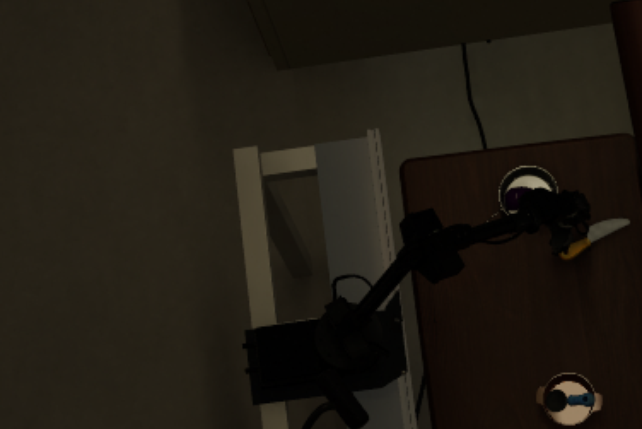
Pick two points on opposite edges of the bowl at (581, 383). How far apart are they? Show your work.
Physical size ≈ 8.8 cm
Opposite edges: (552, 377), (586, 420)
Size in pixels = sqrt((586 - 552)^2 + (420 - 377)^2) = 55 px
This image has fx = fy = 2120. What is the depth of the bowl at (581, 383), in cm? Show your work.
Depth = focal length * physical size / size in pixels = 2120 * 8.8 / 55 = 339.2 cm
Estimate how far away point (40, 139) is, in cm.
424.8
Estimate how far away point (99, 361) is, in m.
4.13
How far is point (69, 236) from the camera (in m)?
4.19
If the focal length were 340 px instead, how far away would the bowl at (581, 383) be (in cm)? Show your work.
Depth = focal length * physical size / size in pixels = 340 * 8.8 / 55 = 54.4 cm
